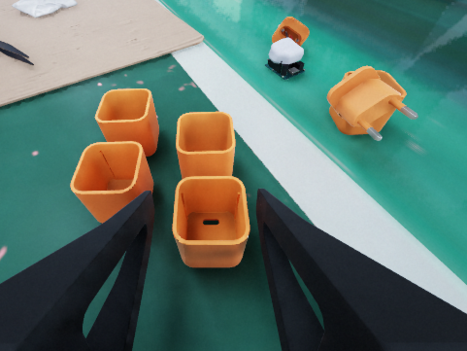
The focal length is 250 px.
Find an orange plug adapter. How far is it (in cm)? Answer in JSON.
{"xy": [360, 94], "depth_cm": 14.8}
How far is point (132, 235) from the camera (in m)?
0.085
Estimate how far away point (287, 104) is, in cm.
21.3
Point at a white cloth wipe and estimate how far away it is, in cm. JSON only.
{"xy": [49, 1], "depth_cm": 34.1}
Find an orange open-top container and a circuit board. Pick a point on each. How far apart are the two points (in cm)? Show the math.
Orange open-top container: at (214, 190), depth ≈ 12.4 cm
Circuit board: at (279, 60), depth ≈ 22.8 cm
Offset in the image plane ≈ 11.8 cm
Depth offset = 22.8 - 12.4 = 10.4 cm
Distance = sqrt(offset in the image plane^2 + depth offset^2) = sqrt(11.8^2 + 10.4^2) = 15.7 cm
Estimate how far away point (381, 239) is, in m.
0.130
